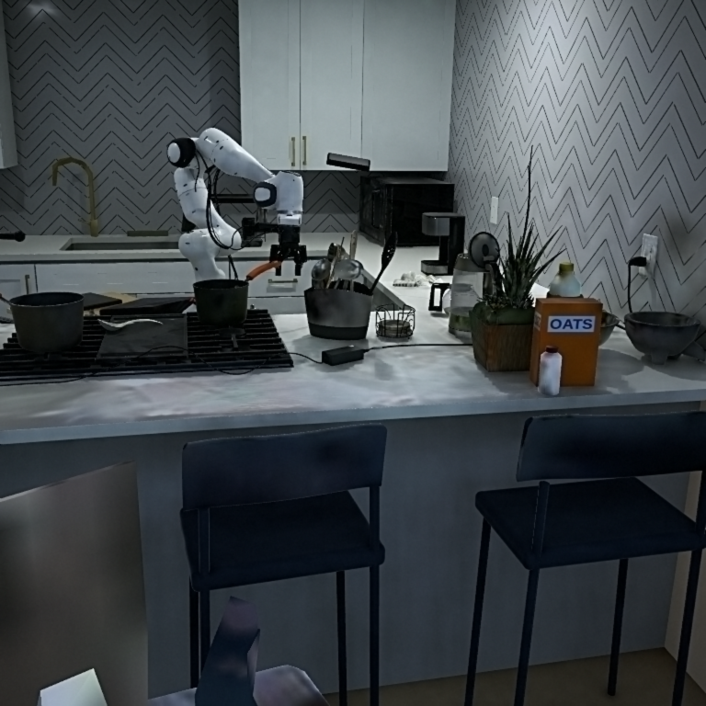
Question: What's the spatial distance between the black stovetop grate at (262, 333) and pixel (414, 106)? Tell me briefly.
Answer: Somewhere around 2.35 meters.

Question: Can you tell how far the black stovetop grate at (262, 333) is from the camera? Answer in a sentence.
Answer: That's 2.30 meters.

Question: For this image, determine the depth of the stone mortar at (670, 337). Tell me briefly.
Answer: About 2.13 meters.

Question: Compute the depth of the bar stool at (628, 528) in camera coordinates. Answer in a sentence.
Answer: It's roughly 1.81 meters from the lens.

